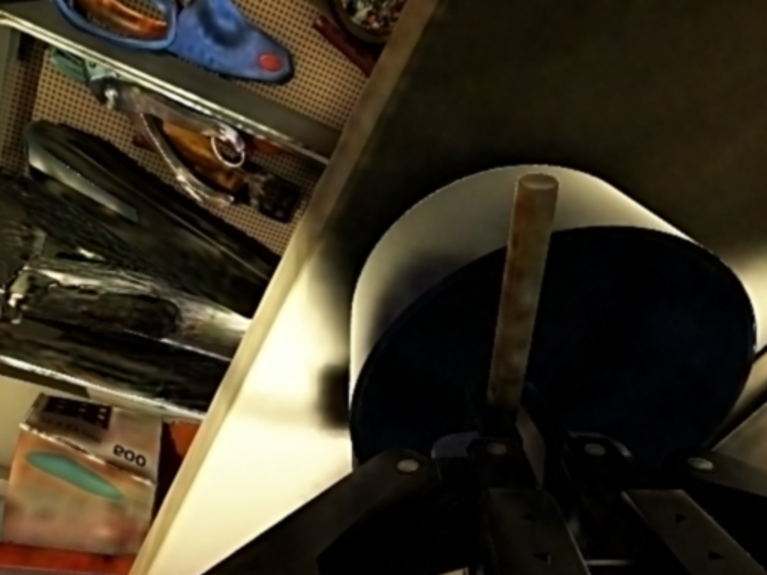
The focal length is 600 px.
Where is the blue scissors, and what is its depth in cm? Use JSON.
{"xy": [195, 29], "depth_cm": 30.1}
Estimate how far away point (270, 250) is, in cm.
40.6
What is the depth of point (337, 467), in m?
0.238
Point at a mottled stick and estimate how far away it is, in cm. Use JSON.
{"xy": [522, 279], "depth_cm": 12.3}
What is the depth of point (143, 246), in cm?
35.5
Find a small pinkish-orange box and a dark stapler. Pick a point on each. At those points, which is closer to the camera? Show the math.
Small pinkish-orange box: at (71, 466), depth ≈ 39.4 cm
Dark stapler: at (199, 256), depth ≈ 35.0 cm
Comparison: 35.0 < 39.4
Answer: dark stapler
